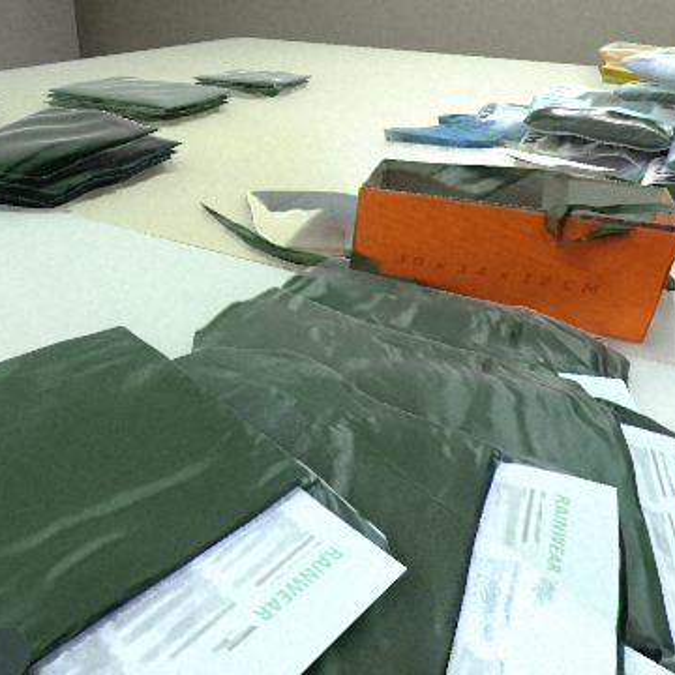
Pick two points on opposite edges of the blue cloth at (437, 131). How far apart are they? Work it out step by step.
Real span ~ 24.0 cm
Opposite edges: (384, 131), (498, 131)
Span in the image = 498 - 384 = 114 px
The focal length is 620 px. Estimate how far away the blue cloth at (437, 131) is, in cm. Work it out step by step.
Depth = focal length * real span / span in the image = 620 * 24.0 / 114 = 130.5 cm
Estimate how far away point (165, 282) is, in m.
0.715
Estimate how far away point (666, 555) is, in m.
0.373
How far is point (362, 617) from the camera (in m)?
0.325
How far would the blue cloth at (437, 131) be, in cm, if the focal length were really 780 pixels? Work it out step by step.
Depth = focal length * real span / span in the image = 780 * 24.0 / 114 = 164.2 cm
